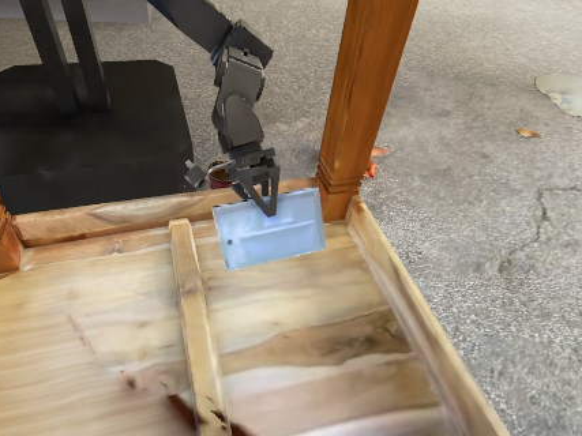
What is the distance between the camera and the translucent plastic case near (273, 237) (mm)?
629

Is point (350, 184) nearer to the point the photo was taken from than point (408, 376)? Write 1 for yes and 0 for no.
0

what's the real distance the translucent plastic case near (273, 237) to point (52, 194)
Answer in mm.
792

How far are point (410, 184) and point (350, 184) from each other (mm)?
857

